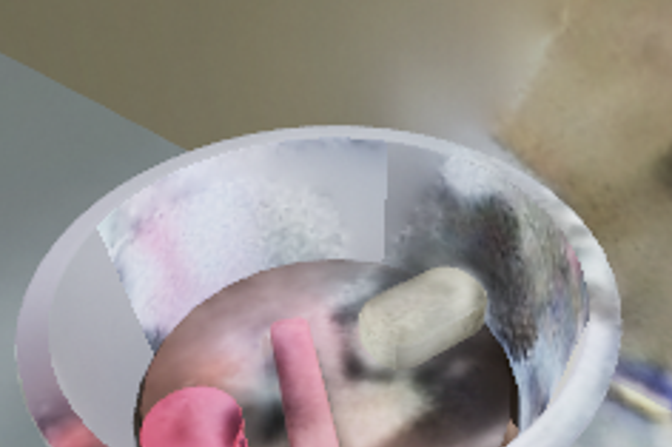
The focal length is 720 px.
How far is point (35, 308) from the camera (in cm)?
11.2
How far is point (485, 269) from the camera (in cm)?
14.9
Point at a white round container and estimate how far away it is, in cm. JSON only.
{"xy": [101, 306], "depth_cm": 13.1}
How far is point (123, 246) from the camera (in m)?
0.137
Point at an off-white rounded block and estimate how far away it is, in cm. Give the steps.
Location: (442, 300)
Endpoints: (364, 346), (482, 287)
Size in the image = √((482 - 364)² + (346 - 287)²) = 132 px
True size ≈ 2.6 cm
Distance = focal length × true size / size in the image = 720 × 2.6 / 132 = 14.2 cm
